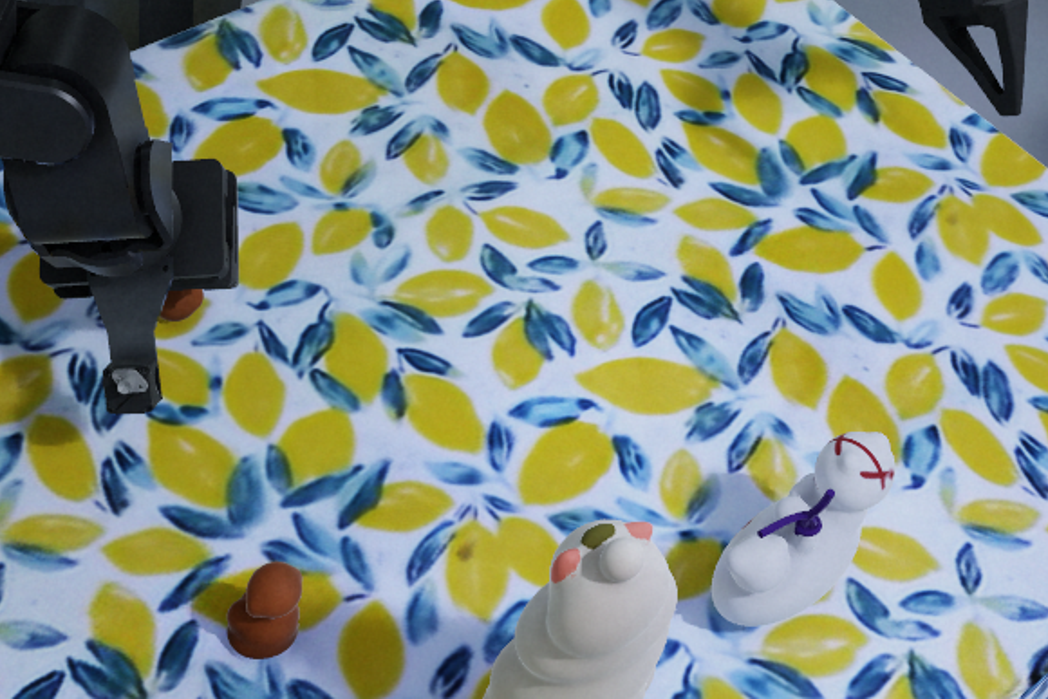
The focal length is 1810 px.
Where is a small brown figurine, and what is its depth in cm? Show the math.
Pixel: (259, 611)
Opposite edges: (229, 607), (299, 613)
Size in pixels = sqrt((299 - 229)**2 + (613 - 607)**2) = 70 px
True size ~ 3.7 cm
Distance from the camera = focal length * true size / size in pixels = 1810 * 3.7 / 70 = 95.7 cm
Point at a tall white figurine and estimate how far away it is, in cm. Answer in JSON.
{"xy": [559, 656], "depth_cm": 82.0}
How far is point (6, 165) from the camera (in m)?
0.868
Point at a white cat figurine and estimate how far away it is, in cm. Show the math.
Pixel: (850, 479)
Opposite edges: (725, 617), (892, 454)
Size in pixels = sqrt((892 - 725)**2 + (617 - 454)**2) = 233 px
True size ~ 12.6 cm
Distance from the camera = focal length * true size / size in pixels = 1810 * 12.6 / 233 = 97.9 cm
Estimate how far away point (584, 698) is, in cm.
85.6
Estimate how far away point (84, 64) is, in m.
0.844
